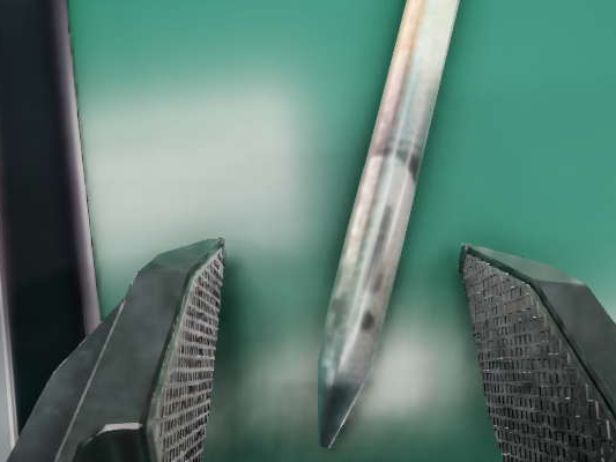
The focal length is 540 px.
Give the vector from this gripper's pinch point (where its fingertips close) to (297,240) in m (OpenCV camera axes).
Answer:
(-0.007, -0.002, 0.008)

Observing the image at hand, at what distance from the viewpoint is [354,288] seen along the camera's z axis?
99mm

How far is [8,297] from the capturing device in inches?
3.38

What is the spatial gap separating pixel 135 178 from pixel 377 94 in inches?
2.13

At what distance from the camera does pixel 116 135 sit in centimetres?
11.4

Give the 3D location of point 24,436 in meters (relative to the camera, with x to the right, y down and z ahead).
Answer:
(-0.030, 0.021, 0.057)

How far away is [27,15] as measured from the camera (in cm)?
10.6

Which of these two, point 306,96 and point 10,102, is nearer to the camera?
point 10,102

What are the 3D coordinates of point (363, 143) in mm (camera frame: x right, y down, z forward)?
(12, -18, 115)

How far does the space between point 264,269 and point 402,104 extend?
0.042m

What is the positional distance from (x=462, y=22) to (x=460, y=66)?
0.010 m

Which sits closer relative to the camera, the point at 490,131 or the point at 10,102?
the point at 10,102

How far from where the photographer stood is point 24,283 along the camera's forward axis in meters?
0.090

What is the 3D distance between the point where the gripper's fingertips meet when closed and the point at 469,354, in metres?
0.034

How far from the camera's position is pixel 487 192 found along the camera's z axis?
0.375 ft

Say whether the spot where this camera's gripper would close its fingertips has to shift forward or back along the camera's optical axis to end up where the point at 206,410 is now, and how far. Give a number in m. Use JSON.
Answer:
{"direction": "back", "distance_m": 0.020}

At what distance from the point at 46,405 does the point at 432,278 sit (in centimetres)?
7.5

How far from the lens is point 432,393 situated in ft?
0.351

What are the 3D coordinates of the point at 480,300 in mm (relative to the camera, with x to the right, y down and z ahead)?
(29, 12, 92)

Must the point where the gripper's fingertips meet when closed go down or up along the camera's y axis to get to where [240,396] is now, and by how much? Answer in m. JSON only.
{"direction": "down", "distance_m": 0.028}

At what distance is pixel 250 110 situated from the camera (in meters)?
0.116

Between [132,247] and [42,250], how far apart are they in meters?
0.018

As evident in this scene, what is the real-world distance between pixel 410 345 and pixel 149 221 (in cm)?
5.8

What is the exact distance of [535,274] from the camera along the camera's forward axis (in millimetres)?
77
